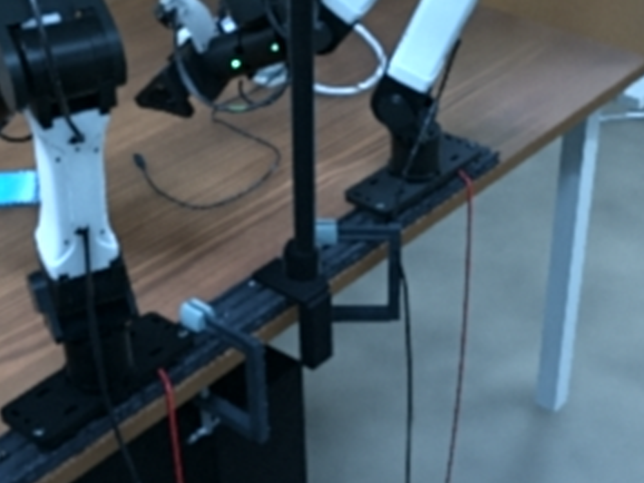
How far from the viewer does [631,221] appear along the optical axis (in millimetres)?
2843

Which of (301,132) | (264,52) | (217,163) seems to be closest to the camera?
(301,132)

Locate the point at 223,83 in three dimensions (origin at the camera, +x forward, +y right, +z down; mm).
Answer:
(1532, -120, -194)

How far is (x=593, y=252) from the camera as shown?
2743mm

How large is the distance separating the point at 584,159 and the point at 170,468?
0.82 m

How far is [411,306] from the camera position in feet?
8.52

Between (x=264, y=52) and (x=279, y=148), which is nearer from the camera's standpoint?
(x=264, y=52)

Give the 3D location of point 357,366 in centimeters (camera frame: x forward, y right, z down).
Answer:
(244.2, 7.0, 24.6)

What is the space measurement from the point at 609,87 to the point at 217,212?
0.64 m

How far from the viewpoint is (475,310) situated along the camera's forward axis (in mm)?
2580

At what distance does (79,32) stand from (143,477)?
105.2cm

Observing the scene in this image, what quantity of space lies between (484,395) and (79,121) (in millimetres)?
1496

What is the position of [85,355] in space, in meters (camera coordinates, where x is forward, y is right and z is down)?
(1.178, -0.222, 0.107)

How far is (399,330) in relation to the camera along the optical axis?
2.53m

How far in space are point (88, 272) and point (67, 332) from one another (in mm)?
75

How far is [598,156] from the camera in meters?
3.09

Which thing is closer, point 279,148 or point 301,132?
point 301,132

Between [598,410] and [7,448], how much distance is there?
140.1 cm

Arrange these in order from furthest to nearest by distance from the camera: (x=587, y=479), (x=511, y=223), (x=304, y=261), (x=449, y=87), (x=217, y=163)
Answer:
(x=511, y=223)
(x=587, y=479)
(x=449, y=87)
(x=217, y=163)
(x=304, y=261)

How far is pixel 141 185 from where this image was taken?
160.8 centimetres

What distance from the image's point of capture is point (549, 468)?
219.5cm

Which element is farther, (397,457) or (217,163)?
(397,457)

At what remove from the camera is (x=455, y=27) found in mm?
1390
